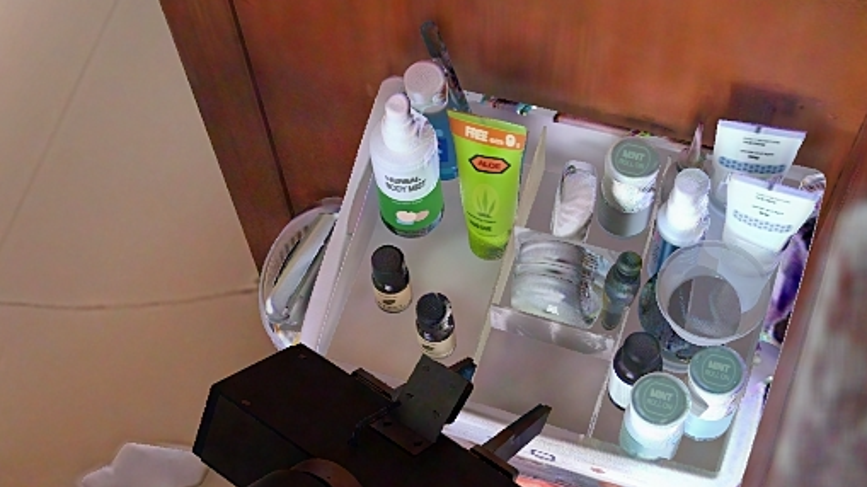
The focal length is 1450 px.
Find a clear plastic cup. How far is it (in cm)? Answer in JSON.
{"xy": [736, 286], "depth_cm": 80.6}
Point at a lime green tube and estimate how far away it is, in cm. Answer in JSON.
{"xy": [489, 159], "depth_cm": 82.5}
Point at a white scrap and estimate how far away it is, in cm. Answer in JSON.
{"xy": [137, 470], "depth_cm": 129.4}
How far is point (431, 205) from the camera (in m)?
0.909
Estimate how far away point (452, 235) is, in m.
0.939
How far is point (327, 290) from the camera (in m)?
0.895
